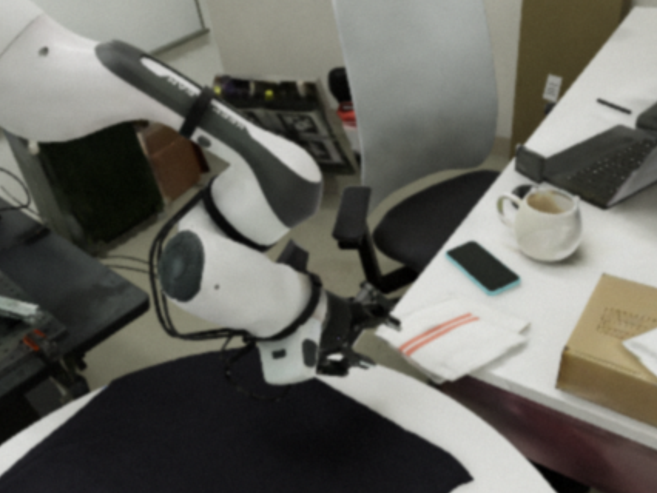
Measured from the camera, the white folded cloth seen at (437, 344) is 83 centimeters away.
The distance between the lens and the laptop seen at (611, 171) is 118 centimeters.
The desk chair seen at (390, 20) is at a depth of 143 centimeters.
The distance from the camera to the cream mug seen at (545, 225) is 94 centimeters.
The camera sees the spot at pixel (79, 207) at a depth of 241 centimeters.
Measured in 3D, the distance from the spot at pixel (79, 207) to the cream mug seen at (545, 225) is 203 centimeters.
